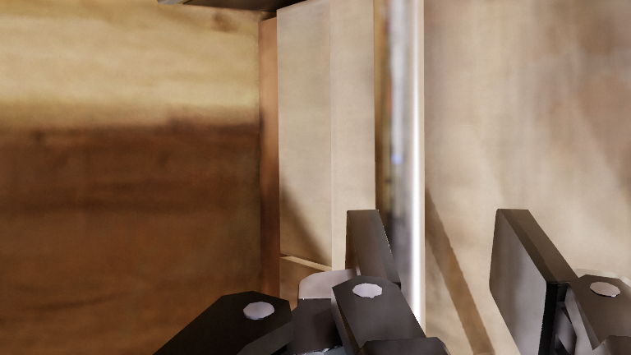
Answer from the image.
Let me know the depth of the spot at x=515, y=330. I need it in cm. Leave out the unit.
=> 15.2
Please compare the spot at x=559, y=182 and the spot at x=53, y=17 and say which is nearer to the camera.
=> spot at x=559, y=182
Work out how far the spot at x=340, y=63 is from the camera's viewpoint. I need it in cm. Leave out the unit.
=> 25.4
